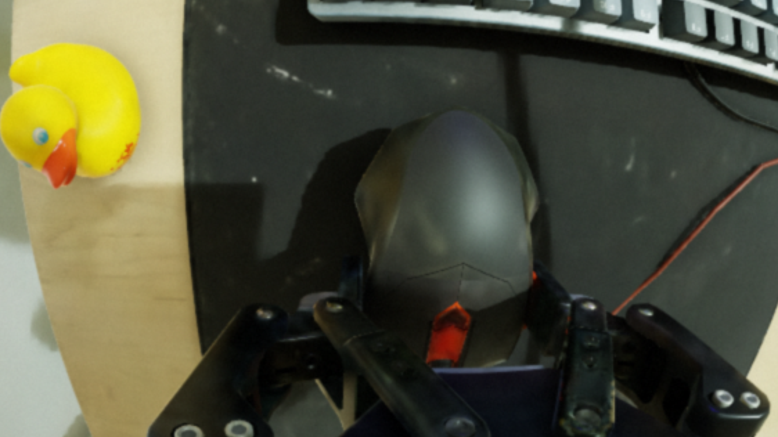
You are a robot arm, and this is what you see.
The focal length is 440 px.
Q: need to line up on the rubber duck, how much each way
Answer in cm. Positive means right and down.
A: [-15.5, -6.7]
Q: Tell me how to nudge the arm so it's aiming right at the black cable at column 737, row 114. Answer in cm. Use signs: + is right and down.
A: [17.7, -7.4]
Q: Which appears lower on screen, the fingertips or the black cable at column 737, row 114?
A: the fingertips
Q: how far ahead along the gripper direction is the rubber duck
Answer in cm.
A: 1.2
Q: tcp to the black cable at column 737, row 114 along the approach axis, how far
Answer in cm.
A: 3.0
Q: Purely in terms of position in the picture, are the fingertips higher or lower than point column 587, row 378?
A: higher
